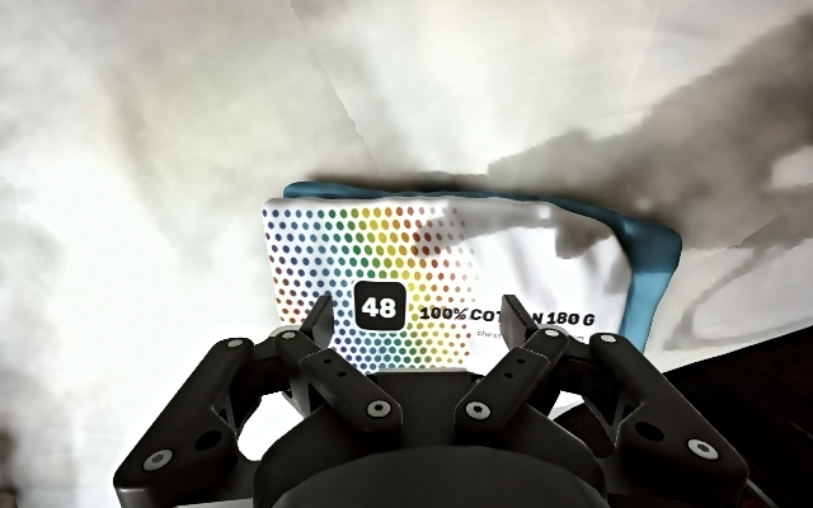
<question>How far left or right of the fingertips is the spot at x=257, y=413? Use a full sentence.</question>
<answer>To line the gripper up with the spot at x=257, y=413, it needs to move 14.2 cm left.</answer>
<question>What's the vertical misalignment between the gripper heading and the spot at x=38, y=480, seen in the wrist cam? Use a full sentence.</question>
<answer>To bring the jaws onto the spot at x=38, y=480 vertically in the wrist view, the gripper should travel 21.0 cm down.</answer>
<question>Next target the spot at x=670, y=362: what gripper-frame move gets the fingertips there? Use a full sentence.</question>
<answer>In the tool frame, the spot at x=670, y=362 is offset from the fingertips by 24.1 cm right, 10.8 cm down and 9.8 cm forward.</answer>
<question>What is the remaining forward travel for the fingers to reach the spot at x=257, y=413? Use a full sentence.</question>
<answer>Measured along the approach axis, the fingertips are short of the spot at x=257, y=413 by 7.7 cm.</answer>
<question>How far past the fingertips, in the pointing direction, is the spot at x=38, y=480? Use a full sentence.</question>
<answer>In the pointing direction, the distance still to close between the jaws and the spot at x=38, y=480 is 6.2 cm.</answer>
<question>Checking alignment with the spot at x=38, y=480: does the arm go left or right? Use a full sentence.</question>
<answer>Relative to my fingers, the spot at x=38, y=480 is on my left.</answer>
<question>Please tell me how far I should go up or down in the tool frame to center on the spot at x=257, y=413. Use a full sentence.</question>
<answer>Looking through the wrist camera, the vertical separation between the gripper's forward line and the spot at x=257, y=413 is 14.7 cm down.</answer>
